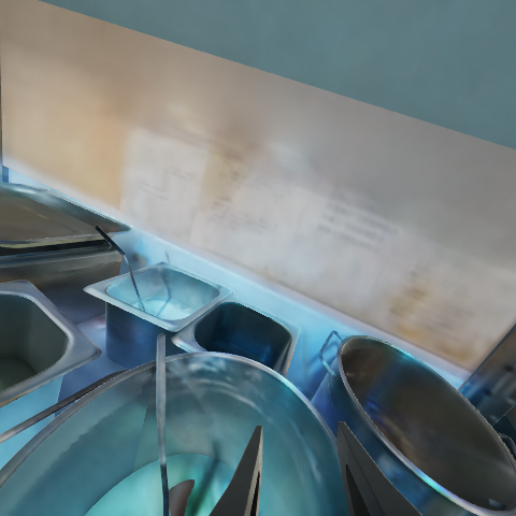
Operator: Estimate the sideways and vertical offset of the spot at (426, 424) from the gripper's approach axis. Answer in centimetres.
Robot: Right by 22.5 centimeters and down by 22.4 centimeters
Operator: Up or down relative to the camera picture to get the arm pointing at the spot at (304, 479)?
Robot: Down
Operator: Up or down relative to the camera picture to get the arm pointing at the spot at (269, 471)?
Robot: Down
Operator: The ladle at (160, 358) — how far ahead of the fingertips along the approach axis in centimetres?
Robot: Approximately 7.7 centimeters
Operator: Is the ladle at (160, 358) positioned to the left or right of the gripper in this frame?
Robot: Left
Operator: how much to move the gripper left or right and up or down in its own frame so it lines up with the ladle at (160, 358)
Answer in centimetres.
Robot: Left by 11.7 centimeters and down by 1.7 centimeters
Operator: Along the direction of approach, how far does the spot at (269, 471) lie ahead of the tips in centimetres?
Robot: Approximately 9.3 centimeters
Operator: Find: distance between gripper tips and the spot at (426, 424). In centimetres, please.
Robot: Approximately 36.9 centimeters
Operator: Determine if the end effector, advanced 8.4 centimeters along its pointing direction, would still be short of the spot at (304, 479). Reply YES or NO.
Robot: NO
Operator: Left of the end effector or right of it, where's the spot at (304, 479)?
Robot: Right
